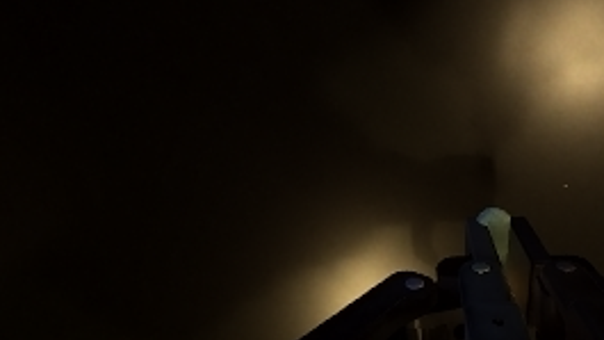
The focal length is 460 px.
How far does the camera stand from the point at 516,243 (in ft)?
0.443

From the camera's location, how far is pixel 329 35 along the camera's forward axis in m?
0.199

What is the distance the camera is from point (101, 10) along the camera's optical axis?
21.7 centimetres

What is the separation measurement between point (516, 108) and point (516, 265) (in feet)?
0.272

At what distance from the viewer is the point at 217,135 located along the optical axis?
0.223 meters

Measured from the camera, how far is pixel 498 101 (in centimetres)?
18.9

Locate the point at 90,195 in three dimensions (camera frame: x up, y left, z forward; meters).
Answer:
(-0.014, 0.090, 0.245)

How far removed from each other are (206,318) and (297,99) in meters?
0.126

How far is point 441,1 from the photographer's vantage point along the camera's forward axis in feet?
0.604

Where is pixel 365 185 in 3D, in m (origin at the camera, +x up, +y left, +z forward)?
(-0.008, -0.033, 0.214)

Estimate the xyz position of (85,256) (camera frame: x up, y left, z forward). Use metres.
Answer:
(-0.044, 0.098, 0.257)

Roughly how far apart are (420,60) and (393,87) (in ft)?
0.053

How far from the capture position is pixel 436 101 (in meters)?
0.196

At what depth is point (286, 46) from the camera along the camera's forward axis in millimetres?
204

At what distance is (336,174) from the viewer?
216 mm
